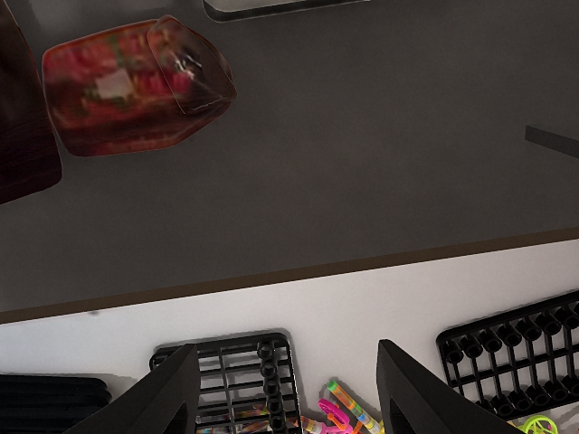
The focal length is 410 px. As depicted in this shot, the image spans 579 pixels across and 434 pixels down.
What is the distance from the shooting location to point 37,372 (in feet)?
1.027

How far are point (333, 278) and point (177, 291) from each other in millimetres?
115

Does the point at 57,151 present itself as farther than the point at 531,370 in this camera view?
Yes

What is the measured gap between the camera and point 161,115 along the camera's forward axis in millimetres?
718

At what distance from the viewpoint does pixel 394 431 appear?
9.5 centimetres

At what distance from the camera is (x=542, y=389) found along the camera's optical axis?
0.333m

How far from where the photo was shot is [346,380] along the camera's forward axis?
1.079 feet

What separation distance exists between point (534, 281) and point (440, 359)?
9.2 centimetres

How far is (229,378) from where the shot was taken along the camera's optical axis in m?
0.323

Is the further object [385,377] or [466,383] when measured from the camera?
[466,383]

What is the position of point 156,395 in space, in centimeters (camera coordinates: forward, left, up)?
(7.9, 2.6, -3.4)

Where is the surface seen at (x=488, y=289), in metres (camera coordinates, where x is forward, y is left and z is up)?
(0.302, -0.147, -0.054)

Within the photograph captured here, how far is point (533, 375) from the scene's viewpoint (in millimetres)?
328

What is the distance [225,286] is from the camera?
29.9cm

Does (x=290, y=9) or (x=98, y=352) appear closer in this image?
(x=98, y=352)

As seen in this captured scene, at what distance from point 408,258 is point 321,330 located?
0.085 meters

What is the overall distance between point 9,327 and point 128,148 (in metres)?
0.491

